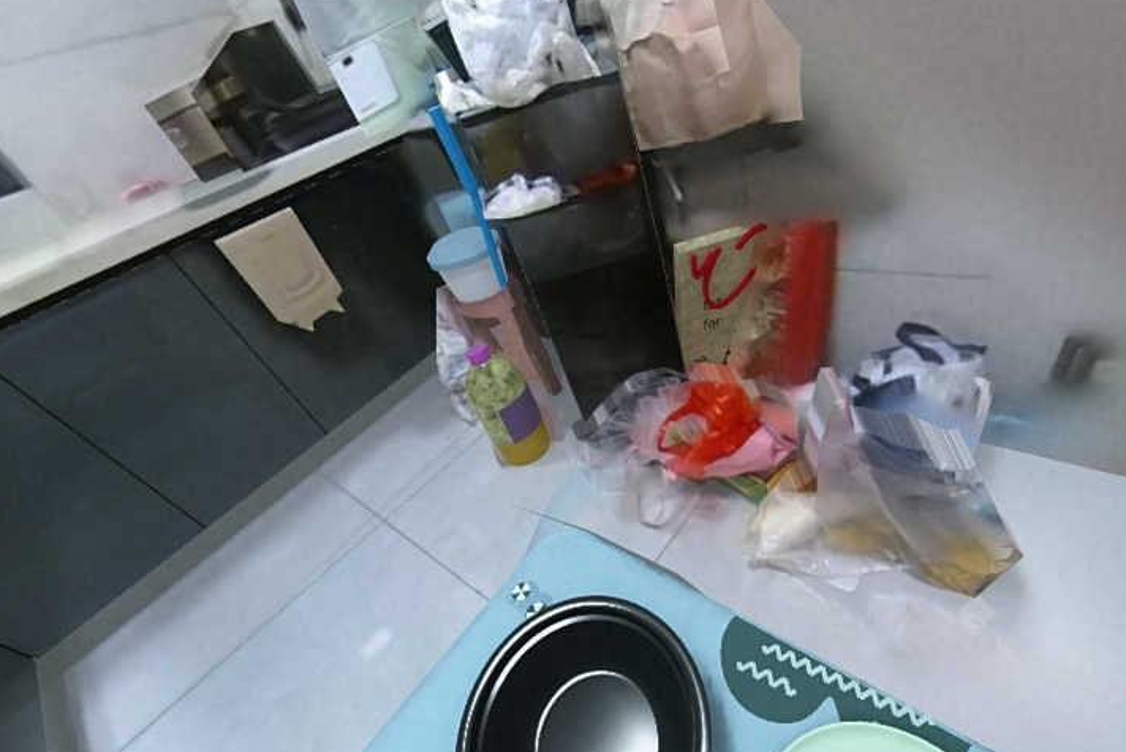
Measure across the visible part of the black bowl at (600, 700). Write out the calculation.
Physical size ≈ 15.9 cm
Edge pixels: (460, 723), (709, 723)
Size in pixels = 709 − 460 = 249 px
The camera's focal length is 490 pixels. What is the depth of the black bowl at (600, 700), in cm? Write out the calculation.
Depth = focal length × physical size / size in pixels = 490 × 15.9 / 249 = 31.3 cm
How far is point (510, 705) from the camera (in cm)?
33.7
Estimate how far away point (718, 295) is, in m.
1.023
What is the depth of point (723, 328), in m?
1.105
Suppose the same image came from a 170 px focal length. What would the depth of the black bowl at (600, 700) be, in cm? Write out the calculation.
Depth = focal length × physical size / size in pixels = 170 × 15.9 / 249 = 10.9 cm
